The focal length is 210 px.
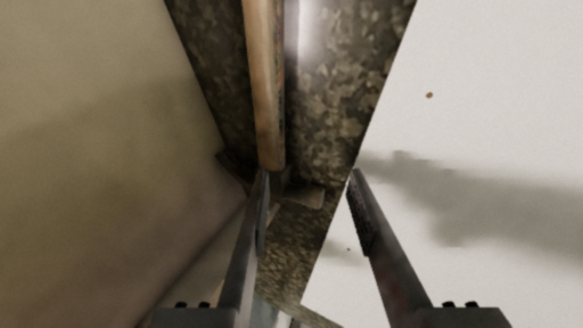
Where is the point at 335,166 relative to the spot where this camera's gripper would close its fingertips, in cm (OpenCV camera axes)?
(3.4, -1.1, 7.1)

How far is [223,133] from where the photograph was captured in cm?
25.8

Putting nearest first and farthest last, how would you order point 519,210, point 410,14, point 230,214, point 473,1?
point 473,1
point 410,14
point 519,210
point 230,214

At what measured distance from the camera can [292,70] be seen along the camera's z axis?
0.612ft

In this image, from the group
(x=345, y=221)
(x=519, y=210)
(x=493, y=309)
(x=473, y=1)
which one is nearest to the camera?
(x=493, y=309)

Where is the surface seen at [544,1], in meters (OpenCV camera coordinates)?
(0.131, -0.084, 0.107)

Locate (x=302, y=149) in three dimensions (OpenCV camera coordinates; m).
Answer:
(0.012, -0.015, 0.225)

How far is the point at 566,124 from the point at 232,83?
0.254 meters

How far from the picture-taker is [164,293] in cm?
19.3

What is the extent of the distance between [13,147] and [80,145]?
0.029 m

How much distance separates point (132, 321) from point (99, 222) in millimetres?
88

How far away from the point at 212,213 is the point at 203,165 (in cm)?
5.8

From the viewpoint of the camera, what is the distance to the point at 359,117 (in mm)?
185

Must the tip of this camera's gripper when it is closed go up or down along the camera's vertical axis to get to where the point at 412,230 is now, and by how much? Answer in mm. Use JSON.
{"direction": "down", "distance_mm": 53}

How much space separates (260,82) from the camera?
0.584 ft

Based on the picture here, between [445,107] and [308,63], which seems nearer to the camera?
[445,107]

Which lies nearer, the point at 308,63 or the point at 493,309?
the point at 493,309

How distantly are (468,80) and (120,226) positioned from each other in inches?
10.69

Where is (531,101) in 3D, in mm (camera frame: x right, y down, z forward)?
(147, -38, 128)

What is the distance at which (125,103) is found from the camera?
0.557 ft

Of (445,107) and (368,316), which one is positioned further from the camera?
(368,316)

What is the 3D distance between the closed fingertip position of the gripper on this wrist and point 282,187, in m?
0.090

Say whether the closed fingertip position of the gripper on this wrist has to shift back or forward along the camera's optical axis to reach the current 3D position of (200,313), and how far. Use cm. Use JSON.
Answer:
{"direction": "back", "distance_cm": 8.1}

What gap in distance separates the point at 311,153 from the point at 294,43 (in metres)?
0.103

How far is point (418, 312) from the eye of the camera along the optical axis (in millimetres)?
70

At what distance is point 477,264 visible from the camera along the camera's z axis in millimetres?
199

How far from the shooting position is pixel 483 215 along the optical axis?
173 mm
